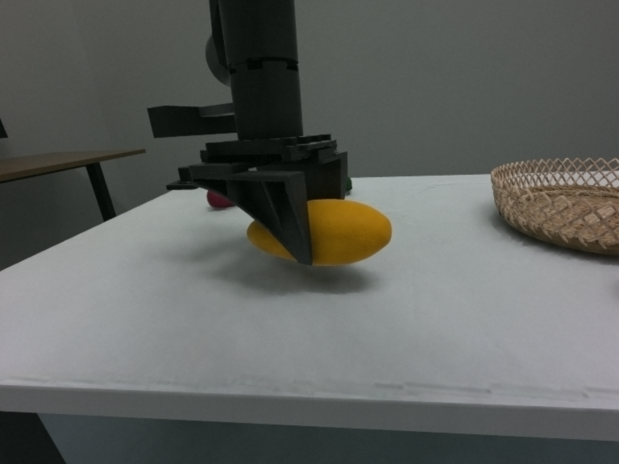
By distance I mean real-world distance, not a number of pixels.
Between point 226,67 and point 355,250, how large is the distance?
0.655ft

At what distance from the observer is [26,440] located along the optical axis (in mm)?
277

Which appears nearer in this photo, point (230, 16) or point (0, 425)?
point (230, 16)

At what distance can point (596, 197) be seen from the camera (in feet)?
1.46

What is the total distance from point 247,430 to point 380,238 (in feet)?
3.09

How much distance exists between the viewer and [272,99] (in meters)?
0.21

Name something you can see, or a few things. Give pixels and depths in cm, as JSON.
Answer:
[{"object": "tan wicker basket", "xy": [538, 217], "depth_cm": 37.8}, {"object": "yellow elongated fruit", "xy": [334, 227], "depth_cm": 22.2}]

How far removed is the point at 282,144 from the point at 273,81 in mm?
48

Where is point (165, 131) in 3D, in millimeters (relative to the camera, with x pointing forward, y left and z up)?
(247, 125, 87)

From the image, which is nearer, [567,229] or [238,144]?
[238,144]

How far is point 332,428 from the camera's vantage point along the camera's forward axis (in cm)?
88.6

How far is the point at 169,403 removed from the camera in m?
0.17

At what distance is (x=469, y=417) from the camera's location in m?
0.15

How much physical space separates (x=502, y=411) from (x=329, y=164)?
21.4cm

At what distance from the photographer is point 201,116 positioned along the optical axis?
26.8 cm

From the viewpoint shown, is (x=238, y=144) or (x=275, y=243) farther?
(x=275, y=243)

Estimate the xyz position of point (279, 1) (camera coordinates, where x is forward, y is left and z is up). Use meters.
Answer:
(0.198, 0.021, 0.161)

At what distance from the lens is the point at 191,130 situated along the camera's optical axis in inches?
10.31
